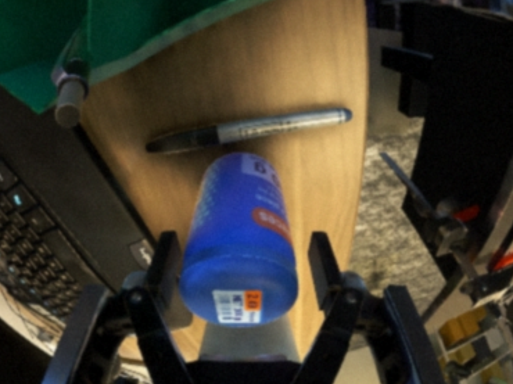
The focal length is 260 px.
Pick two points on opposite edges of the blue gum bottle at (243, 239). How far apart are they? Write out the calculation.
True size ~ 5.0 cm
Edge pixels: (187, 239), (292, 239)
Apparent size = 292 - 187 = 105 px
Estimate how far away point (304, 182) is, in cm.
18.7
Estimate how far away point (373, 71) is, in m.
0.736
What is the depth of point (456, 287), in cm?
21.6
